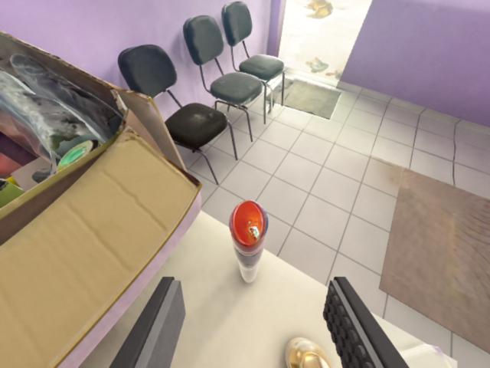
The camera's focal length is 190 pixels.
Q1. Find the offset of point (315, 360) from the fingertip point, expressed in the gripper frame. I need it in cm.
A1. 7.5 cm right, 18.6 cm down, 6.3 cm forward

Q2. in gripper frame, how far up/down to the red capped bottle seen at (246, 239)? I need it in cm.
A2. 2.4 cm down

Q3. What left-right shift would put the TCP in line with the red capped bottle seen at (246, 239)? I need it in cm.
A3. 0.2 cm left

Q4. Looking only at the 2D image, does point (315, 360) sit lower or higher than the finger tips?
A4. lower

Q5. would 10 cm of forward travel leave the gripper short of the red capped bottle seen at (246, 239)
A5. no

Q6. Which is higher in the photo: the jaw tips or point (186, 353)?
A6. the jaw tips

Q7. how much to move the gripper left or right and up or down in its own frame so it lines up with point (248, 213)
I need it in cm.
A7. 0.1 cm left, 1.1 cm down

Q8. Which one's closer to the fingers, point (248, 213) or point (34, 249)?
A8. point (248, 213)

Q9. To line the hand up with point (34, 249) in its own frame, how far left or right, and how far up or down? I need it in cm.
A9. 16.5 cm left, 2.5 cm down

